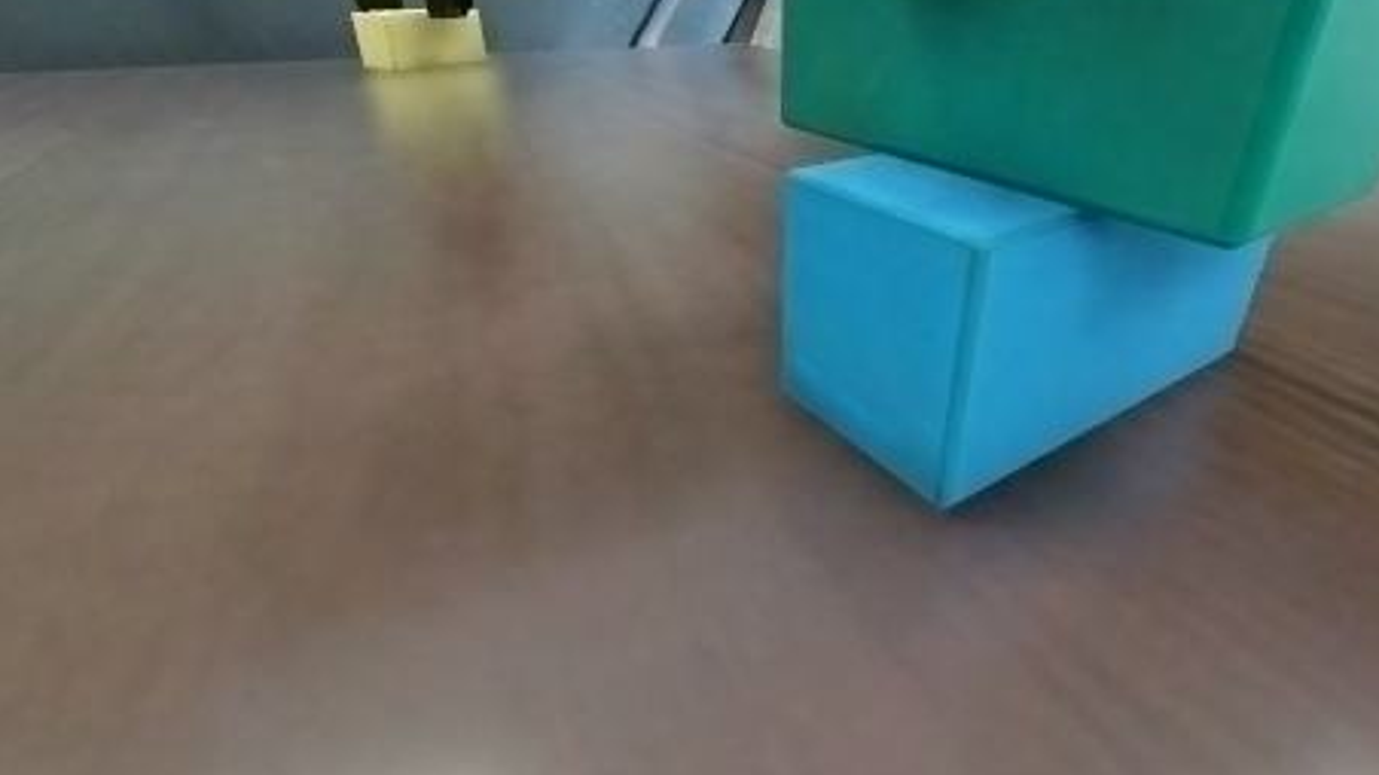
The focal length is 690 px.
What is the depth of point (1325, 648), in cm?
5.6
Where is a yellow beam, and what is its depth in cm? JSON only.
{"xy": [388, 35], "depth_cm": 36.6}
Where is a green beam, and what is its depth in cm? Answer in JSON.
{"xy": [1099, 32], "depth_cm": 5.6}
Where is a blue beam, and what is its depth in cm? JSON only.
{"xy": [986, 306], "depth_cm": 5.9}
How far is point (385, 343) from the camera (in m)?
0.102
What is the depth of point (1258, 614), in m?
0.059
